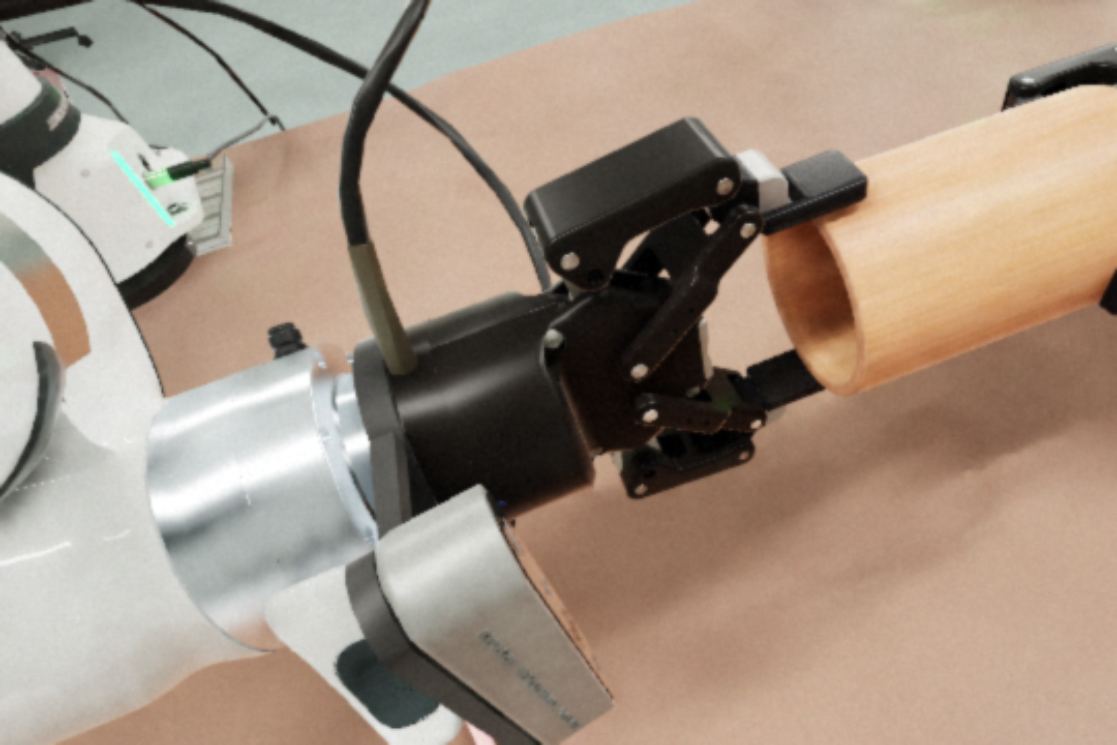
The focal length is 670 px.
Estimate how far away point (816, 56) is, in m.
0.739
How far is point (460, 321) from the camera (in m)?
0.213
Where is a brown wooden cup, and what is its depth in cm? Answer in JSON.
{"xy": [838, 282], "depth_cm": 28.8}
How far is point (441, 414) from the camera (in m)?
0.197
